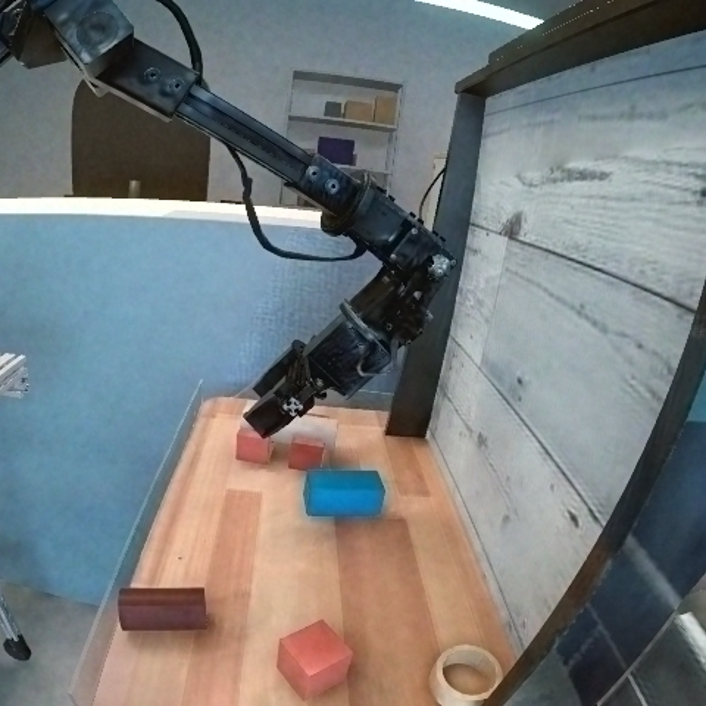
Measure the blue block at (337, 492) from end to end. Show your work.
Real span ≈ 6.5 cm
Edges: (303, 492), (385, 492)
Span in pixels = 385 − 303 = 82 px
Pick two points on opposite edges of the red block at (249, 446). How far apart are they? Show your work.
Real span ≈ 3.2 cm
Edges: (237, 444), (271, 450)
Span in pixels = √((271 − 237)² + (450 − 444)²) = 35 px
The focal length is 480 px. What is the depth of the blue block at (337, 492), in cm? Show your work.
Depth = focal length × real span ÷ span in pixels = 480 × 6.5 ÷ 82 = 38.0 cm
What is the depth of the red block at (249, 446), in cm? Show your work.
Depth = focal length × real span ÷ span in pixels = 480 × 3.2 ÷ 35 = 43.9 cm
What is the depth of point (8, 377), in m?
0.41
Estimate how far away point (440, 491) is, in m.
0.41
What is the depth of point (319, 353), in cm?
34.0
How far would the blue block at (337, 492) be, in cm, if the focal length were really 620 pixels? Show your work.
Depth = focal length × real span ÷ span in pixels = 620 × 6.5 ÷ 82 = 49.1 cm
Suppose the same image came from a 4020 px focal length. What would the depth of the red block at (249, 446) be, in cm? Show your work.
Depth = focal length × real span ÷ span in pixels = 4020 × 3.2 ÷ 35 = 367.5 cm
